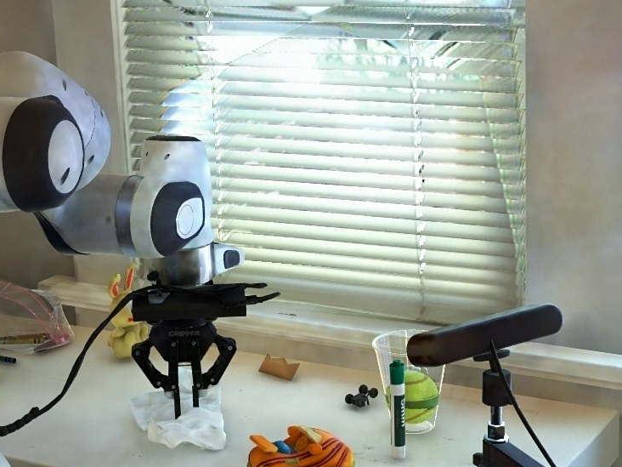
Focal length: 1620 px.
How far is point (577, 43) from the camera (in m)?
1.937
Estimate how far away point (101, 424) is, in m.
2.070
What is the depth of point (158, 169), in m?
1.887
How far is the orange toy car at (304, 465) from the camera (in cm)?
184.3
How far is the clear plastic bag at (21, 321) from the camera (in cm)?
245.5
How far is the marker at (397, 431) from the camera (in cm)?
200.9
